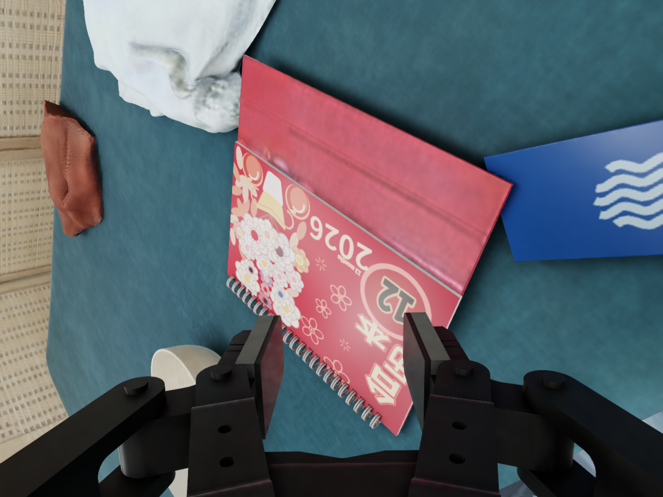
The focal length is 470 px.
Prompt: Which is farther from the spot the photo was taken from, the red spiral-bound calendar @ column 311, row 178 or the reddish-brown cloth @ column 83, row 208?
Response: the reddish-brown cloth

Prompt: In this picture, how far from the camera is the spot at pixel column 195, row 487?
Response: 69mm

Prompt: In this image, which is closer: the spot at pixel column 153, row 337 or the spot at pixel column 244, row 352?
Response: the spot at pixel column 244, row 352

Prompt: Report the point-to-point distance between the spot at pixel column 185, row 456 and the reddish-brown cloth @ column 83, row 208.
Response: 633mm

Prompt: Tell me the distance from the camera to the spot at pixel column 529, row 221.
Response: 225mm

